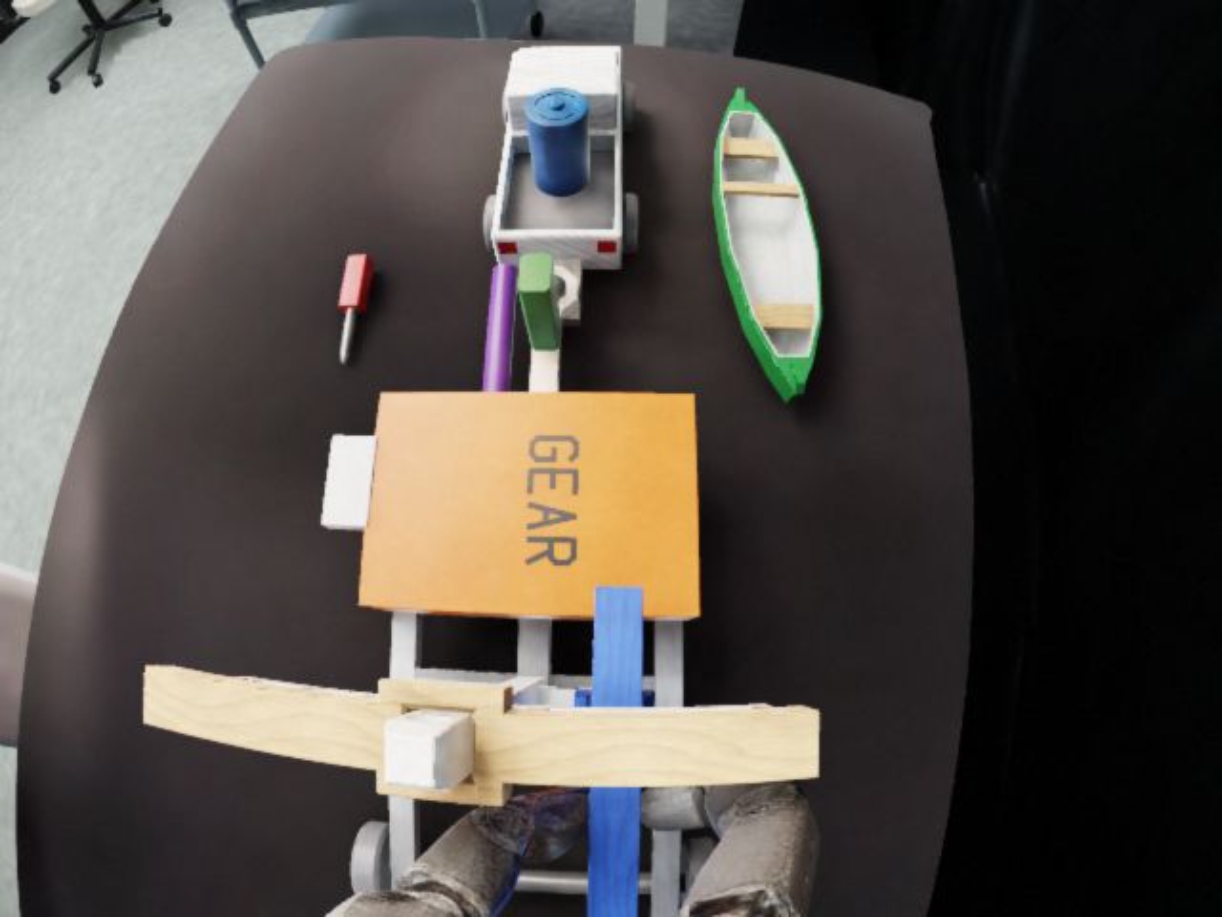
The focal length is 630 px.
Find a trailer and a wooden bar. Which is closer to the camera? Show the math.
Trailer: pixel (527, 522), depth ≈ 24.6 cm
Wooden bar: pixel (524, 749), depth ≈ 11.1 cm
Compare the depths: 11.1 < 24.6
Answer: wooden bar
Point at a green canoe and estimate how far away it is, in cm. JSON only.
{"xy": [778, 321], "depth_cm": 33.3}
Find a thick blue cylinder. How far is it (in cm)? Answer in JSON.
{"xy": [568, 142], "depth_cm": 30.1}
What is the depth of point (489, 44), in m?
0.439
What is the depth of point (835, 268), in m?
0.371
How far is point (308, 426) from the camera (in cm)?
33.7
